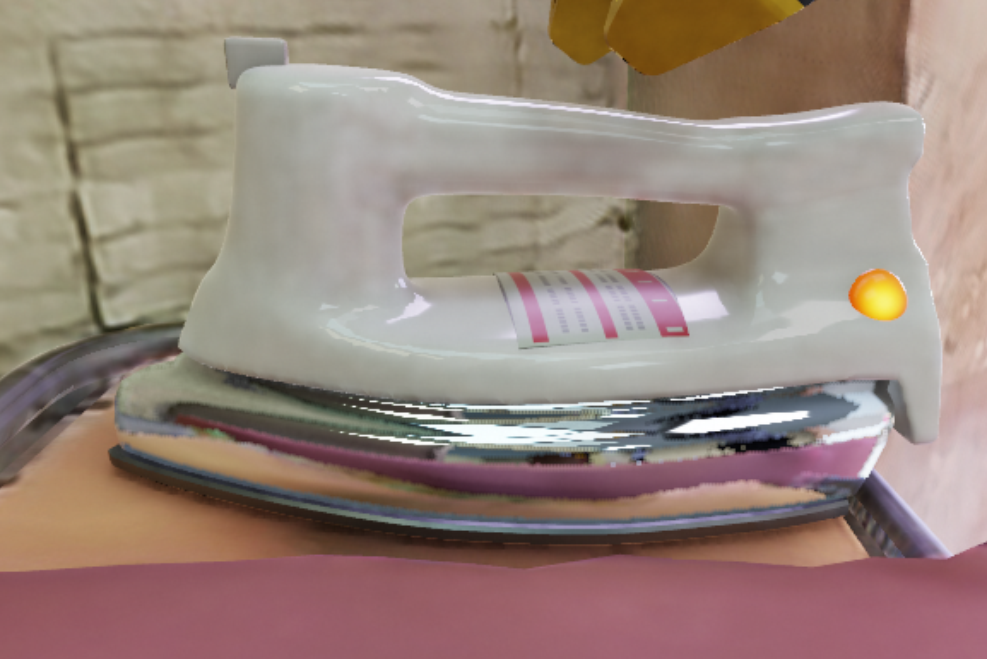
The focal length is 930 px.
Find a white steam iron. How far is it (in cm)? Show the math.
Pixel: (709, 344)
Opposite edges: (207, 273), (942, 349)
Apparent size = √((942 − 207)² + (349 − 273)²) = 739 px
Physical size ≈ 20.7 cm
Distance from the camera = focal length × physical size / apparent size = 930 × 20.7 / 739 = 26.1 cm
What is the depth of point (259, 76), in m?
0.235
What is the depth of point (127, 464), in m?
0.260
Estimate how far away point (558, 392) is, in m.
0.243
